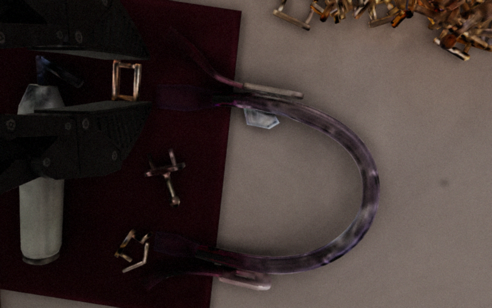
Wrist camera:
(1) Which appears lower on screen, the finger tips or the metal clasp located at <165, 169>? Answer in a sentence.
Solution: In the photo, the metal clasp located at <165, 169> appears lower than the finger tips.
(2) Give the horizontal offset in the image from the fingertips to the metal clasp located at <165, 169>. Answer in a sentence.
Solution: Lining my fingers up with the metal clasp located at <165, 169> takes a sideways move of 12 mm to the right.
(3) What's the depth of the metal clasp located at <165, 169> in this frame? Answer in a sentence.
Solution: In camera coordinates, the metal clasp located at <165, 169> has a depth of 233 mm.
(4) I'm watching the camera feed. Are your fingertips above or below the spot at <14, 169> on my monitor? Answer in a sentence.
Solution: The fingertips appear above the spot at <14, 169> in the camera image.
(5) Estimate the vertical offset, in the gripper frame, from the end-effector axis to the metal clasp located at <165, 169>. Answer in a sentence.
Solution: According to the wrist camera, the metal clasp located at <165, 169> sits relative to the claw's center line at 57 mm down.
